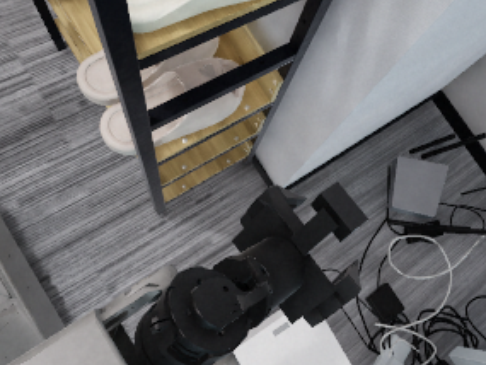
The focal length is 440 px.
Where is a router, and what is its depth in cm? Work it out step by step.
Pixel: (427, 183)
Opposite edges: (410, 214), (420, 160)
Apparent size = √((420 − 410)² + (214 − 160)²) = 55 px
Physical size ≈ 18.1 cm
Distance from the camera = focal length × physical size ÷ apparent size = 440 × 18.1 ÷ 55 = 144.8 cm
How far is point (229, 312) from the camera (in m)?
0.31
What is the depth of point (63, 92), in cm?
125.5
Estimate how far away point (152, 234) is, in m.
1.20
